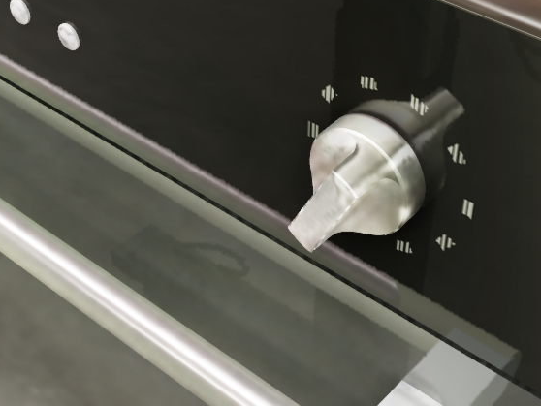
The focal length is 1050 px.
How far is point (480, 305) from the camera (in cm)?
32.2
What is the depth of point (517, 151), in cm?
28.5
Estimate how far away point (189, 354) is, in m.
0.376
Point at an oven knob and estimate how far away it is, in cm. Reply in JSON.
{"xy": [362, 175], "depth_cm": 29.7}
